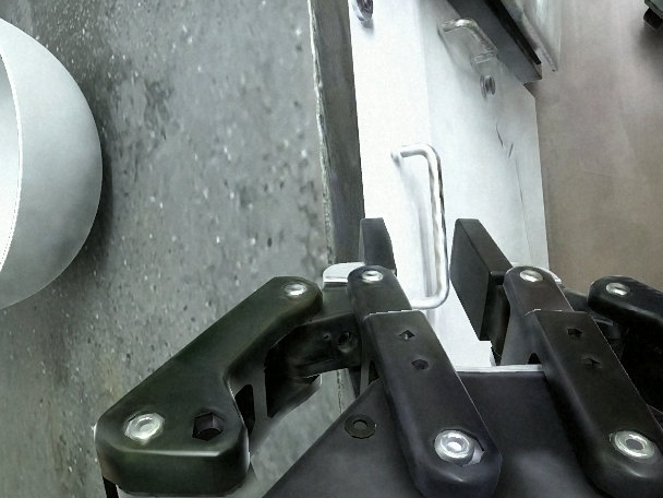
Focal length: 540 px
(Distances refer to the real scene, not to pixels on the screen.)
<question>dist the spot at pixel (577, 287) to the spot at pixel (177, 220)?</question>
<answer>87.7cm</answer>
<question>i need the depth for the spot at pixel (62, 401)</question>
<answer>34.2cm</answer>
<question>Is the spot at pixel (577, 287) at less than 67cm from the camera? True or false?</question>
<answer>False</answer>
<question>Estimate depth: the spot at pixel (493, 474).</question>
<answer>7.1cm</answer>
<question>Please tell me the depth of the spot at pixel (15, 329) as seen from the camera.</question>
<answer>36.7cm</answer>
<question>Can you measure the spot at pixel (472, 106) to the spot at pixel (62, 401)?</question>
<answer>45.7cm</answer>
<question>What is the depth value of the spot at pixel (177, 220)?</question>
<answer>28.4cm</answer>
